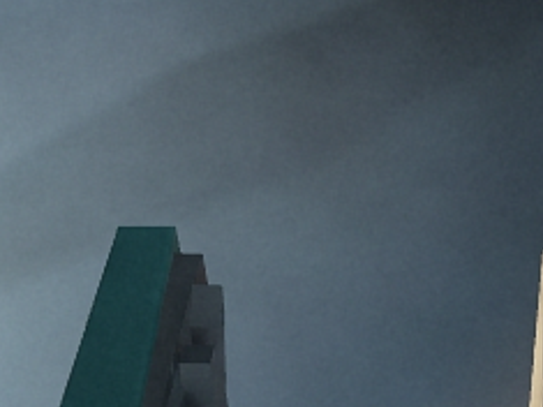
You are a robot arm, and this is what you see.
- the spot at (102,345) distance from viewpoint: 0.086 metres
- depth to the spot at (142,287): 0.089 metres
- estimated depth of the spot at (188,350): 0.086 metres
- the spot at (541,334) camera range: 0.092 metres
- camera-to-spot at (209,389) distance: 0.086 metres
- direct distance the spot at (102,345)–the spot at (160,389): 0.005 metres
